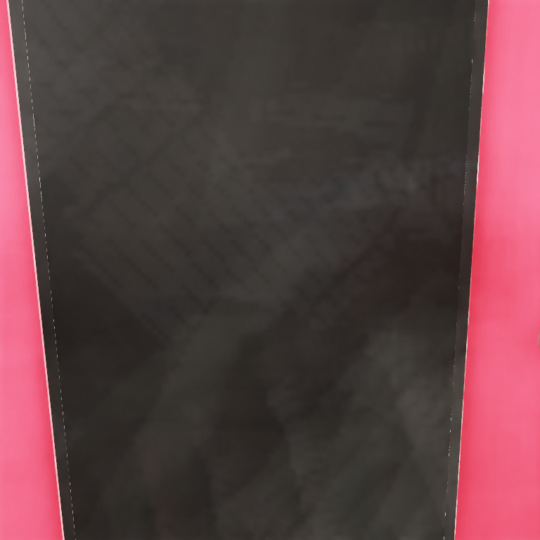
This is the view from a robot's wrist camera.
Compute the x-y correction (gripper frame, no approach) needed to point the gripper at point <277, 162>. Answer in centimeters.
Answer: 0.3 centimeters right and 1.7 centimeters up
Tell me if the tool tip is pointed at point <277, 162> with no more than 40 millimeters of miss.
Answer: yes
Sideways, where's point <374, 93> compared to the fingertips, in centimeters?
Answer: 1.7 centimeters right
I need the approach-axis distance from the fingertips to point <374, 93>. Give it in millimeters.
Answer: roughly 10 millimeters
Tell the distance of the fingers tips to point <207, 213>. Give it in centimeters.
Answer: roughly 1.4 centimeters
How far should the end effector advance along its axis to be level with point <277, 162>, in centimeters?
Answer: roughly 0.8 centimeters
